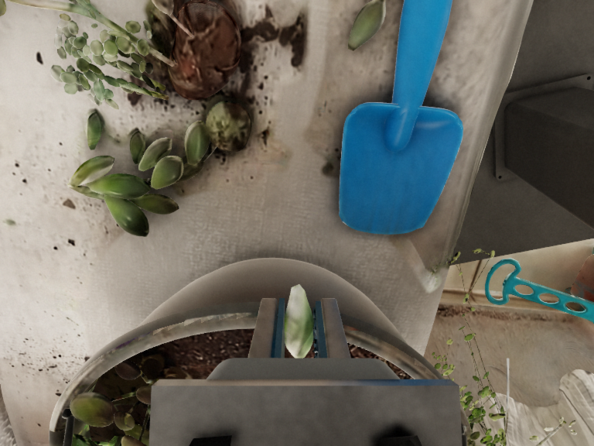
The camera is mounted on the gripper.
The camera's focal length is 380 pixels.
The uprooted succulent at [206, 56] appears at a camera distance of 20.7 cm.
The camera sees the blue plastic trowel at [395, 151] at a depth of 25.2 cm.
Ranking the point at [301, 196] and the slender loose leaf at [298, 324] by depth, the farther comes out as the point at [301, 196].
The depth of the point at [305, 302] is 14.1 cm.
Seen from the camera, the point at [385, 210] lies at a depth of 27.2 cm.
